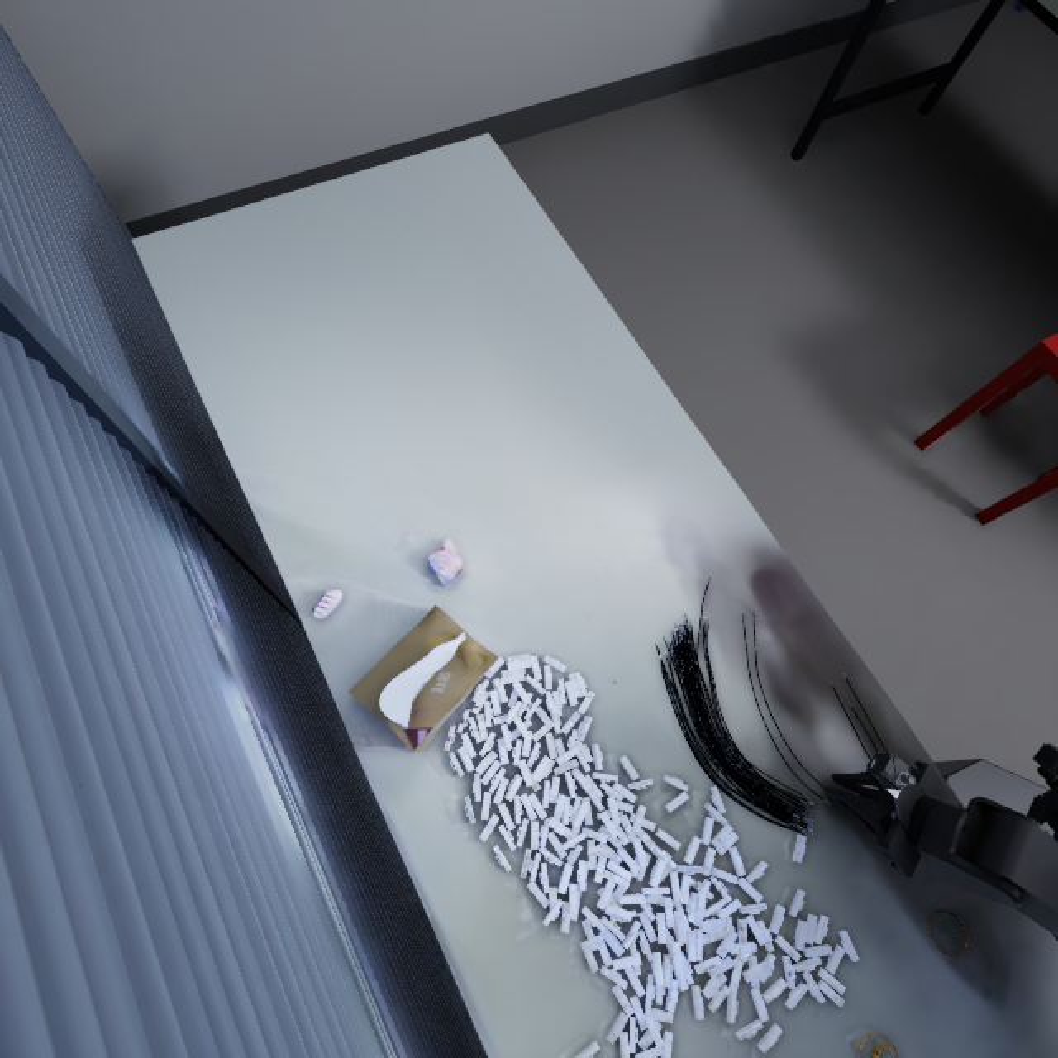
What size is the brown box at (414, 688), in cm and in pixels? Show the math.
Real size ≈ 12.8 cm
Endpoints: (384, 722), (466, 632)
Apparent size = √((466 − 384)² + (722 − 632)²) = 122 px
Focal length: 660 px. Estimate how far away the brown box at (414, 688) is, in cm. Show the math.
Depth = focal length × real size ÷ apparent size = 660 × 12.8 ÷ 122 = 69.2 cm
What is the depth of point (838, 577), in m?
1.692
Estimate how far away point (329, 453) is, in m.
0.873
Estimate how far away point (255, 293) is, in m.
0.958
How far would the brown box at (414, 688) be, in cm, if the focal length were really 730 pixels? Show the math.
Depth = focal length × real size ÷ apparent size = 730 × 12.8 ÷ 122 = 76.6 cm
